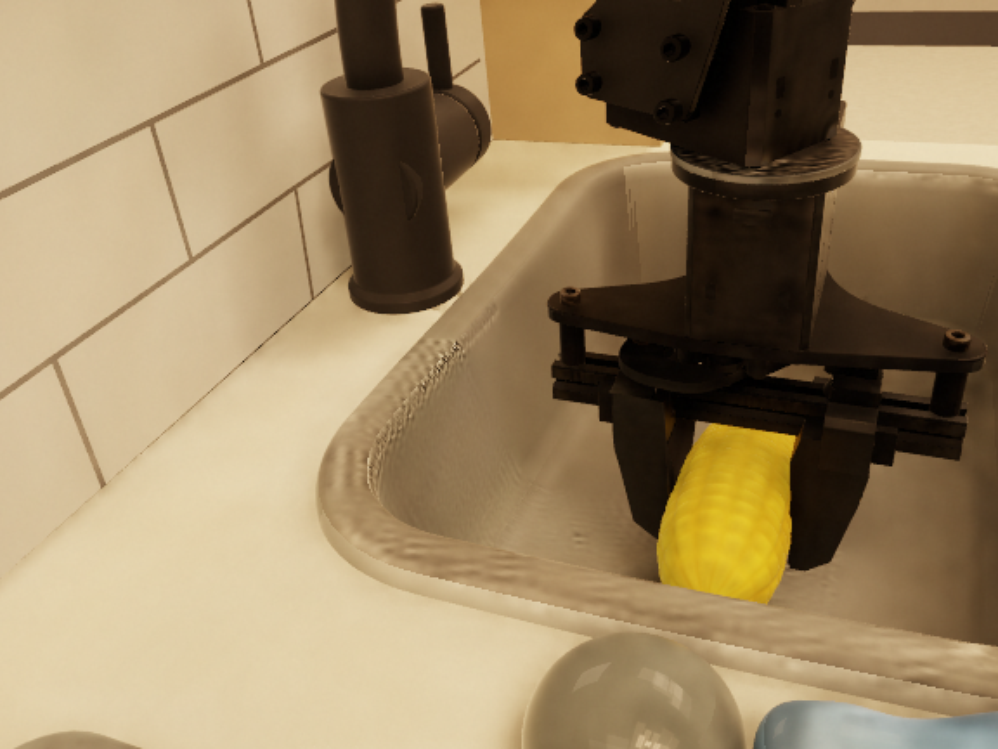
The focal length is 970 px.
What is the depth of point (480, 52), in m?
0.399
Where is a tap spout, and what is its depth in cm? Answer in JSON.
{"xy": [375, 37], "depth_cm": 25.9}
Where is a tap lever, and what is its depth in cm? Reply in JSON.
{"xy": [439, 59], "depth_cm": 30.3}
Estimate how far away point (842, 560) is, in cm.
27.6
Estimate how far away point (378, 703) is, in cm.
16.9
